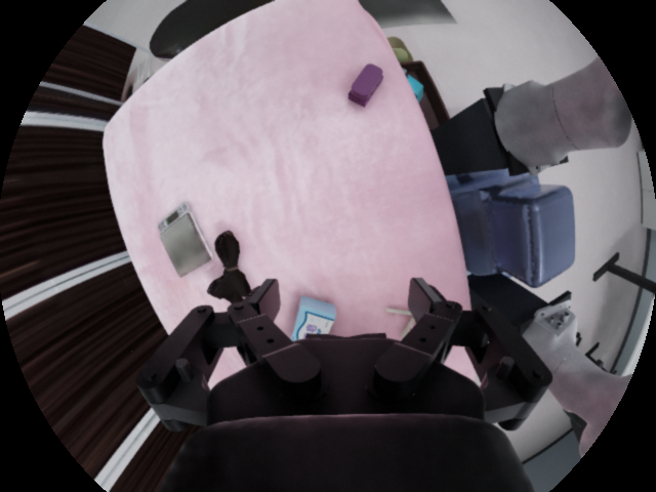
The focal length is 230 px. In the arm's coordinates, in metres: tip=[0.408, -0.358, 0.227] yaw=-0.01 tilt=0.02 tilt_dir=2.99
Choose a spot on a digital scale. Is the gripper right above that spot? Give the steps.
Digital scale: pixel (185, 234)
Spot straight below the gripper: (345, 231)
Gap right in the picture ≈ -0.299 m
Gap up in the picture ≈ 0.005 m
Picture right, in the arm's axes = (cos(yaw), sin(yaw)) = (cos(-0.01), sin(-0.01)) = (1.000, -0.010)
Picture up, in the arm's axes = (-sin(yaw), cos(yaw)) = (0.010, 1.000)
Move = gap right * picture right + gap up * picture up = -0.299 * (1.000, -0.010) + 0.005 * (0.010, 1.000) = (-0.299, 0.008) m
Goal = tip + move = (0.408, -0.358) + (-0.299, 0.008) = (0.109, -0.350) m
Distance to move = sqrt((-0.299)^2 + 0.008^2) = 0.299 m
Lined up (within 0.02 m)? 0.299 >= 0.02, so no
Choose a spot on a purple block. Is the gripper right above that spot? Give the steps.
Purple block: pixel (368, 82)
Spot straight below the gripper: (345, 231)
Gap right in the picture ≈ 0.041 m
Gap up in the picture ≈ 0.232 m
Picture right, in the arm's axes = (cos(yaw), sin(yaw)) = (cos(-0.01), sin(-0.01)) = (1.000, -0.010)
Picture up, in the arm's axes = (-sin(yaw), cos(yaw)) = (0.010, 1.000)
Move = gap right * picture right + gap up * picture up = 0.041 * (1.000, -0.010) + 0.232 * (0.010, 1.000) = (0.043, 0.232) m
Goal = tip + move = (0.408, -0.358) + (0.043, 0.232) = (0.451, -0.126) m
Distance to move = sqrt(0.043^2 + 0.232^2) = 0.236 m
Lined up (within 0.02 m)? 0.236 >= 0.02, so no
